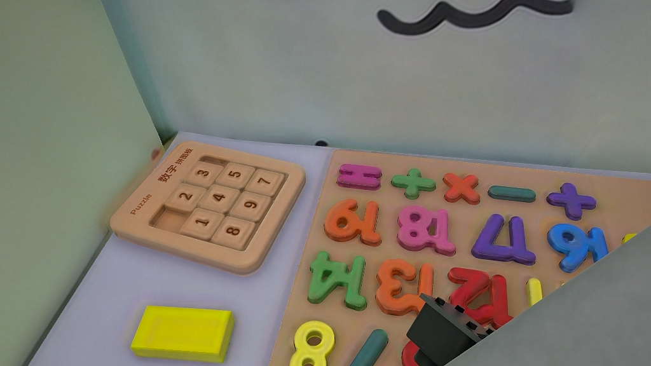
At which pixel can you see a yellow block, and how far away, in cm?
(155, 334), 29.9 cm

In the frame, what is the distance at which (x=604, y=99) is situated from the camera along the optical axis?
1.247ft

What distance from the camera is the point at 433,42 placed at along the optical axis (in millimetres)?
359

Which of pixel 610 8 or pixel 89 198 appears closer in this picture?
pixel 610 8

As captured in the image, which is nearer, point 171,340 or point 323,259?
point 171,340

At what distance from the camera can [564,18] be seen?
0.333 metres

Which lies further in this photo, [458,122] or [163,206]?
[458,122]

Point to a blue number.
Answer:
(572, 246)

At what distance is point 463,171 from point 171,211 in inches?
10.10

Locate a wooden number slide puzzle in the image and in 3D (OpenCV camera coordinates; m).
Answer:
(135, 221), at (-0.155, 0.031, 0.370)

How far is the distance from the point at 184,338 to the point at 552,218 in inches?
11.43

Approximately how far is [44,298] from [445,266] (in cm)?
28.7

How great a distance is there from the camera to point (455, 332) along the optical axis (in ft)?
0.546

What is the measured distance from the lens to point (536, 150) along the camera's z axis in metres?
0.418

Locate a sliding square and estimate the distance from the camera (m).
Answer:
(201,176), 0.405 m

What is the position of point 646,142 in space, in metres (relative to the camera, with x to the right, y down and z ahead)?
(0.285, -0.036, 0.404)

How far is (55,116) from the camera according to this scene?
0.326 meters

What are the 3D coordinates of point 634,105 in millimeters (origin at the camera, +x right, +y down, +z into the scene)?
(260, -65, 383)

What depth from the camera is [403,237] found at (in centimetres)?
35.0

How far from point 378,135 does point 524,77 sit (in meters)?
0.136

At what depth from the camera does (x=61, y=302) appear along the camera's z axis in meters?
0.337
